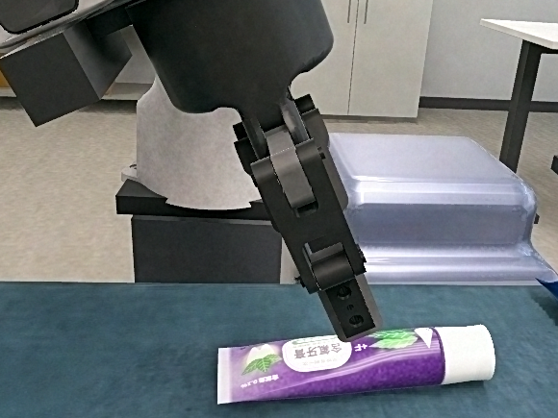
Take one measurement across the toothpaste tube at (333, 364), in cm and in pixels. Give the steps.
Physical span: about 13.2 cm
Edge pixels: (217, 375), (444, 355)
Span in the image = sqrt((444 - 217)^2 + (375 - 355)^2) = 228 px
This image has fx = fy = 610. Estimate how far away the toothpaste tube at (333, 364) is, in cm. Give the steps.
Depth = focal length * physical span / span in the image = 610 * 13.2 / 228 = 35.3 cm
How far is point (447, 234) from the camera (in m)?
0.628
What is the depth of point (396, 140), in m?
0.745
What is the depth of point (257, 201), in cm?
57.4
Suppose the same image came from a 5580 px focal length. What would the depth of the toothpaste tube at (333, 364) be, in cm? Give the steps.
Depth = focal length * physical span / span in the image = 5580 * 13.2 / 228 = 323.1 cm
